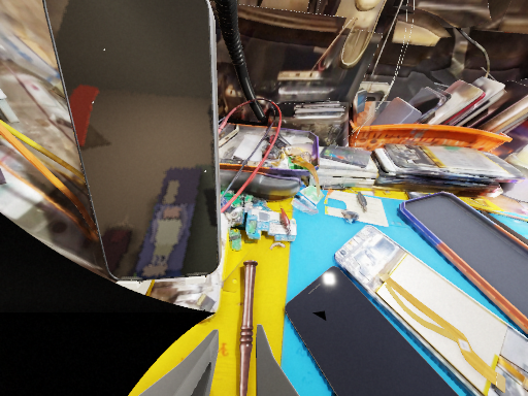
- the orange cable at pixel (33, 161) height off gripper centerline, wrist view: up by 11 cm
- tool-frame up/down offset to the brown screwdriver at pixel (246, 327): down by 3 cm
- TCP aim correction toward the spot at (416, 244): right by 21 cm and up by 2 cm
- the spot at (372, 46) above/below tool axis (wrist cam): up by 28 cm
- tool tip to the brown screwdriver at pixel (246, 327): 5 cm
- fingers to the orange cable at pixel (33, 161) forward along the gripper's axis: 1 cm
